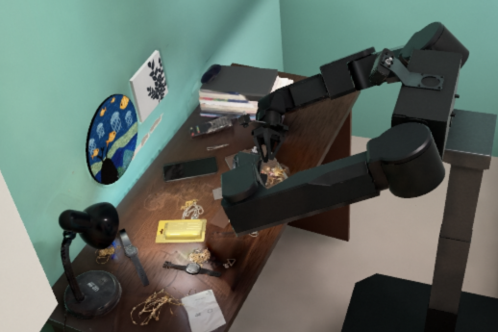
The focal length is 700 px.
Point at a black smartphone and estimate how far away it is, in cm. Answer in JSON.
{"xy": [174, 172], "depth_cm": 214.1}
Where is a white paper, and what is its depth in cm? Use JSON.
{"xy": [202, 318], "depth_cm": 172.6}
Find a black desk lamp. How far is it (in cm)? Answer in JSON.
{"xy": [85, 296], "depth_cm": 178.2}
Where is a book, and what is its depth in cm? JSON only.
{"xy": [262, 78], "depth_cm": 232.8}
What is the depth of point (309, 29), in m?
3.073
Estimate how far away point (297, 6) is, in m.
3.015
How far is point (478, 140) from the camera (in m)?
1.538
